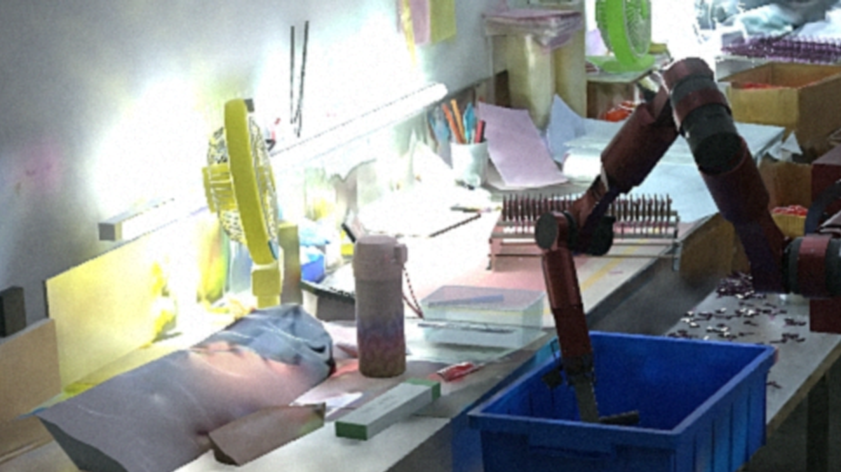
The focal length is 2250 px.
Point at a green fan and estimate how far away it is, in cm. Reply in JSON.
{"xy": [631, 21], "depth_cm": 488.7}
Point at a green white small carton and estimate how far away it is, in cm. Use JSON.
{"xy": [366, 425], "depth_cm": 297.4}
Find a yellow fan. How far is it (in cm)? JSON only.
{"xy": [241, 176], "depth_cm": 326.9}
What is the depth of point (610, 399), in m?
3.411
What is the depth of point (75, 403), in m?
2.900
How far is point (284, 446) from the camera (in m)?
2.974
